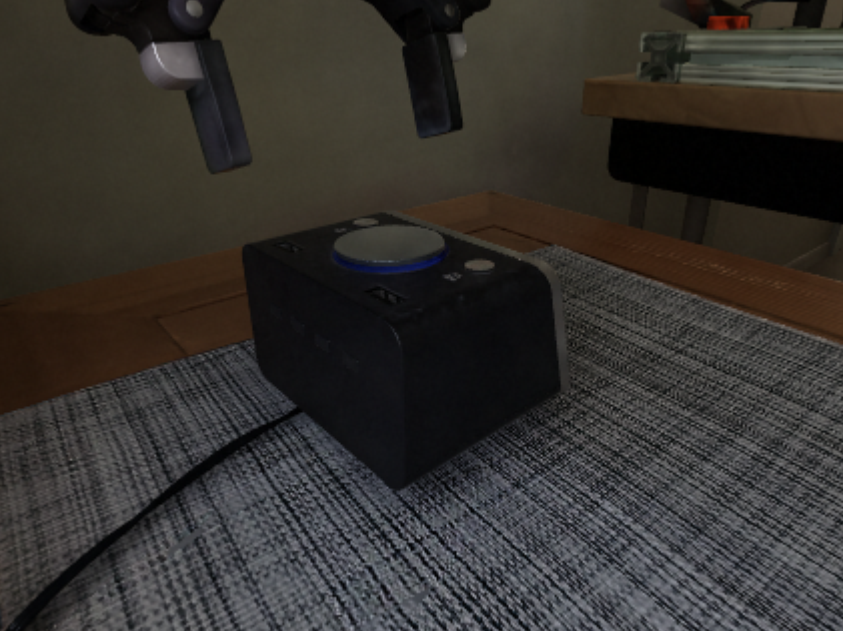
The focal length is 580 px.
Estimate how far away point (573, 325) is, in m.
0.30
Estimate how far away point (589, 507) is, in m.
0.18
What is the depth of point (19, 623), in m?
0.14
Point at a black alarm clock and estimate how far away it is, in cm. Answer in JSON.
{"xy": [417, 343], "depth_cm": 15.8}
